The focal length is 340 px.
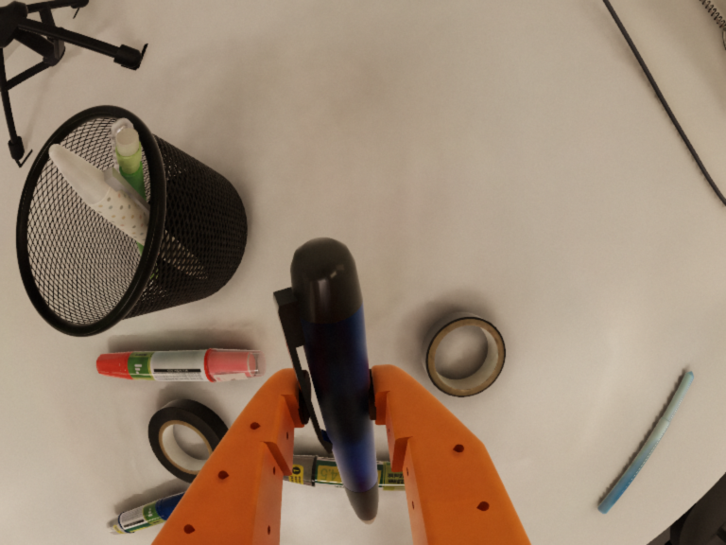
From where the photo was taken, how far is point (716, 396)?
0.641ft

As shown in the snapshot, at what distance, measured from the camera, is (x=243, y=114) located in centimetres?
19.3

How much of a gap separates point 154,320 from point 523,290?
240 mm

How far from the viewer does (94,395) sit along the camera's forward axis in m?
0.20

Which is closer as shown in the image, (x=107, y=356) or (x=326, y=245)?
(x=326, y=245)

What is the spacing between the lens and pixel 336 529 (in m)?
0.20

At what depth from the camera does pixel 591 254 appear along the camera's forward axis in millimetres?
193

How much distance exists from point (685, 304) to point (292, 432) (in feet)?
1.03

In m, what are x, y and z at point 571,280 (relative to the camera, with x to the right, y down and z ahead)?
(0.136, 0.005, 0.194)

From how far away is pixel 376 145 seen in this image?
0.19 metres

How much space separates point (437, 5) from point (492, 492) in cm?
27.1

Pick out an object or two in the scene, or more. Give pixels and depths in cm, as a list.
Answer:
- white pen [92,184]: 6.8 cm
- black mesh pen holder [198,201]: 12.8 cm
- black tape [210,427]: 18.4 cm
- blue marker [145,520]: 18.4 cm
- red marker [146,360]: 18.1 cm

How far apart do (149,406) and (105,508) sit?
0.534ft

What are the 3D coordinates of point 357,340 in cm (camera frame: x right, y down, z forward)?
(-0.1, 1.0, 5.0)

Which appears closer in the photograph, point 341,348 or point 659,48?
point 341,348

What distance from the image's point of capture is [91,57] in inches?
7.58

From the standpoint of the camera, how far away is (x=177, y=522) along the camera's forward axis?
0.107 ft
